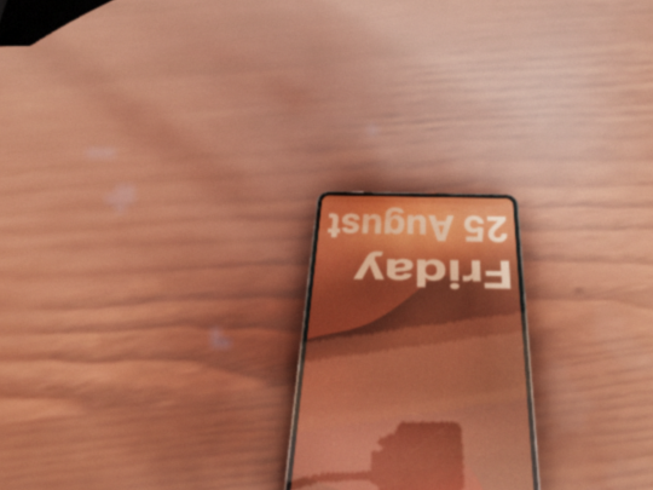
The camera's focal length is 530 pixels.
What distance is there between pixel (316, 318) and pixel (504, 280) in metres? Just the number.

0.068

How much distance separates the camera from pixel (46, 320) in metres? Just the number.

0.212

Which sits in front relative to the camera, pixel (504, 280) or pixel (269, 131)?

pixel (504, 280)

